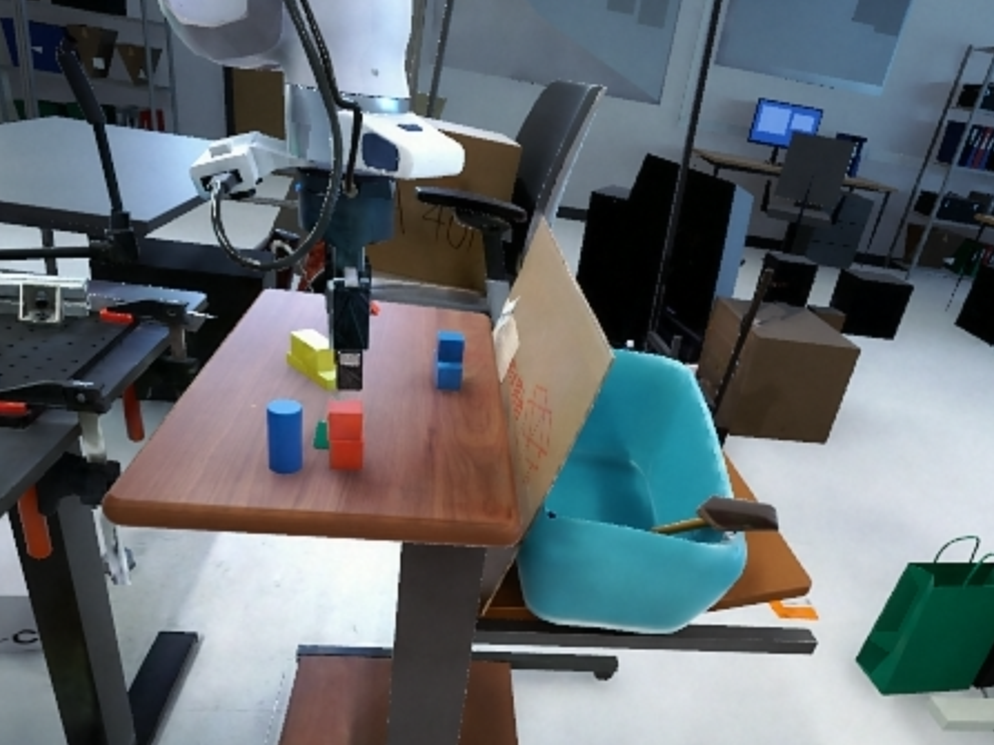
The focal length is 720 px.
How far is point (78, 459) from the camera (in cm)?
73.4
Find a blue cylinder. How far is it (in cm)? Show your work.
Position in the image: (276, 423)
Opposite edges: (284, 400), (284, 473)
Size in pixels = 473 - 400 = 73 px
Physical size ≈ 6.5 cm
Depth = focal length * physical size / size in pixels = 720 * 6.5 / 73 = 64.1 cm
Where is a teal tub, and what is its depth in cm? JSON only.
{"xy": [621, 510], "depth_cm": 94.5}
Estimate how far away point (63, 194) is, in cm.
146.8
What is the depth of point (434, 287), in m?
1.88
